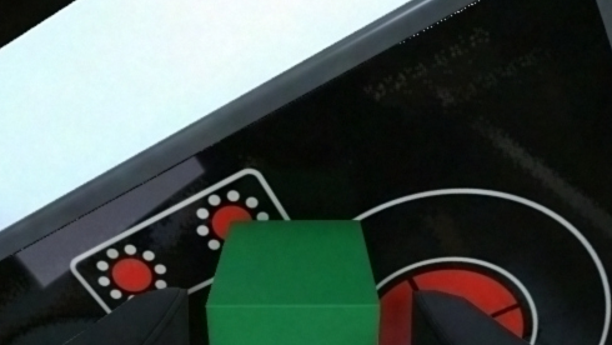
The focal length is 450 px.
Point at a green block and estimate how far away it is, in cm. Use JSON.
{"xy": [310, 288], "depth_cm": 10.5}
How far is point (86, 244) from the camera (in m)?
0.137
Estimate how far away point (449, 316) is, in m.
0.091
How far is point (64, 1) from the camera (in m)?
0.647
